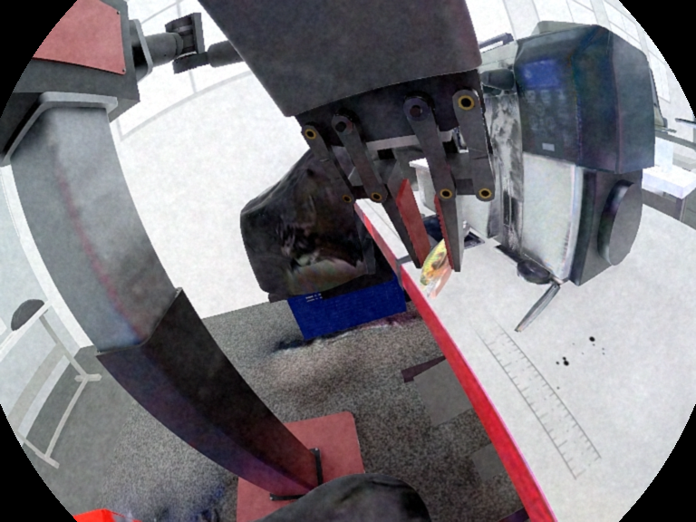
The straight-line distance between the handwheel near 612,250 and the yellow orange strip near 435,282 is 182 millimeters.
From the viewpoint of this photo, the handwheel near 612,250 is 145 millimeters away.
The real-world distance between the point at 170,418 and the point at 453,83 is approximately 561 millimeters.
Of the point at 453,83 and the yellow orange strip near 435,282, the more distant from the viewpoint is the yellow orange strip near 435,282.
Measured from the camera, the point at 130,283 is 267 millimeters away.
